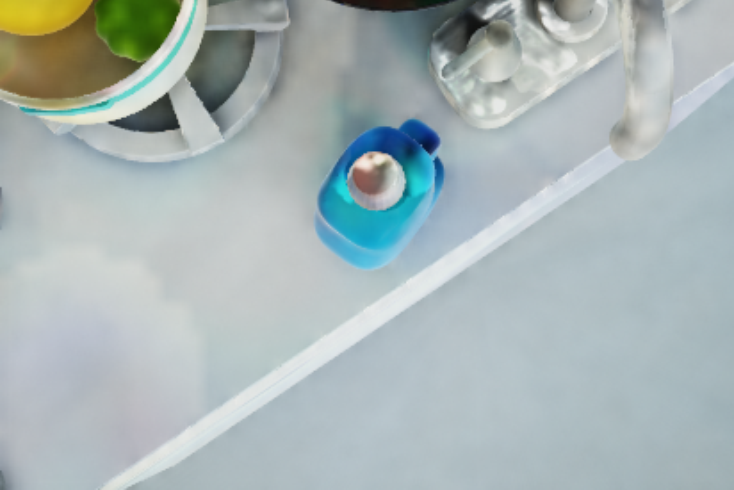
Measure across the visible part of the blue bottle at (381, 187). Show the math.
True size ≈ 7.5 cm
Edges: (336, 256), (425, 123)
Apparent size = √((425 − 336)² + (256 − 123)²) = 160 px
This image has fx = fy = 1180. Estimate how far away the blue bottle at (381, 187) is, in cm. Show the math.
Distance from the camera = focal length × true size ÷ apparent size = 1180 × 7.5 ÷ 160 = 55.3 cm
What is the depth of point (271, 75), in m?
0.611
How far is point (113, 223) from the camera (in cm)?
60.5
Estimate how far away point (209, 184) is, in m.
0.611
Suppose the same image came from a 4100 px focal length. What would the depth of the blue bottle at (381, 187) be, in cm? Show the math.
Distance from the camera = focal length × true size ÷ apparent size = 4100 × 7.5 ÷ 160 = 192.2 cm
